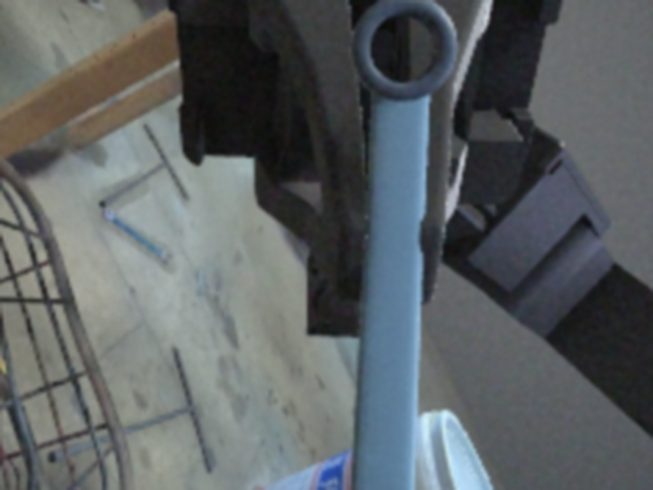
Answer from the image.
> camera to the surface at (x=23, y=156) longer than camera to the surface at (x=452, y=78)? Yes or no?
yes
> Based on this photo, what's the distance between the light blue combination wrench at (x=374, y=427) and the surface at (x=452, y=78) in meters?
0.057m
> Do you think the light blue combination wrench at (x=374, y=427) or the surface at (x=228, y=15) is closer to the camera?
the light blue combination wrench at (x=374, y=427)
